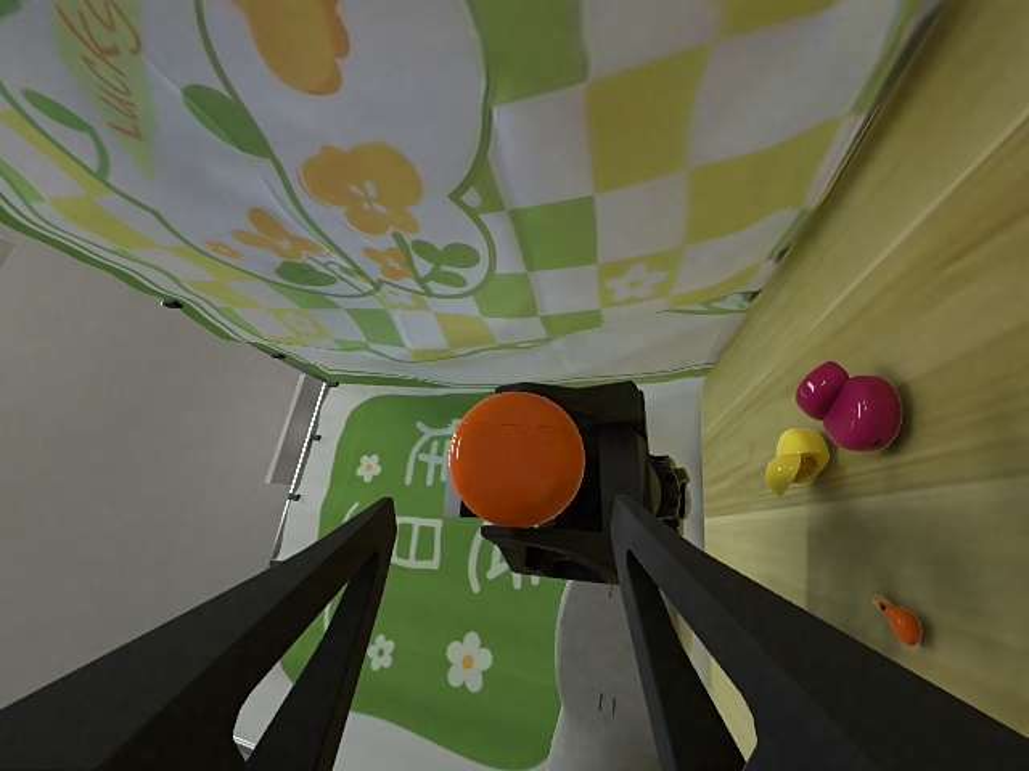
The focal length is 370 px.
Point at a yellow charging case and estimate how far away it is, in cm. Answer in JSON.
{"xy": [809, 448], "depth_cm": 27.9}
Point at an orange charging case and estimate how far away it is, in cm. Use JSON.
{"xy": [526, 444], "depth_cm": 12.8}
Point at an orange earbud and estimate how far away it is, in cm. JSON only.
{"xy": [912, 636], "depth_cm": 18.9}
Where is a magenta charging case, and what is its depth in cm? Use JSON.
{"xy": [851, 412], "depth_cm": 22.0}
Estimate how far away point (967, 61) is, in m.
0.183
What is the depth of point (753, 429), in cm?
44.0
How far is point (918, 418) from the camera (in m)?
0.201
